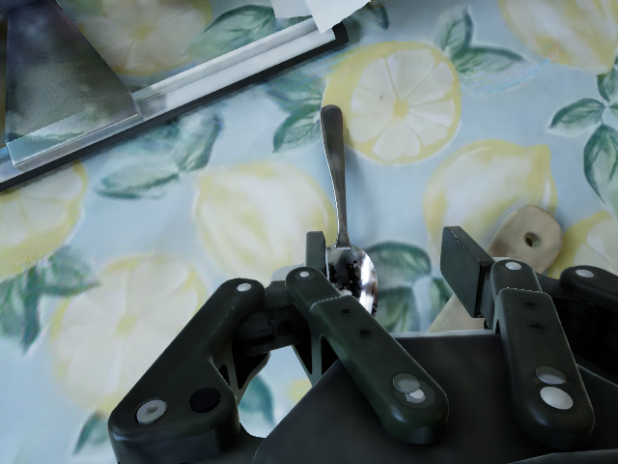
The long narrow bar at <52, 89> and the metal spoon at <353, 271> sit about 18.0cm from each other.
distance from pixel <83, 19> to pixel <12, 366> is roughly 19.4cm
Measured from the camera, the farther of the long narrow bar at <52, 89> and pixel <433, 448> is the long narrow bar at <52, 89>.
The z-distance from the camera to pixel <42, 250> is 19.9cm.
Of the metal spoon at <353, 271> and pixel <83, 19>, nearest the camera position is the metal spoon at <353, 271>.
From the viewpoint of this photo, pixel <349, 308> is 9.6cm away.
The extra depth of pixel <12, 366> over pixel <195, 335> is 9.0cm.
From the lens, pixel <298, 176> is about 20.9cm away.
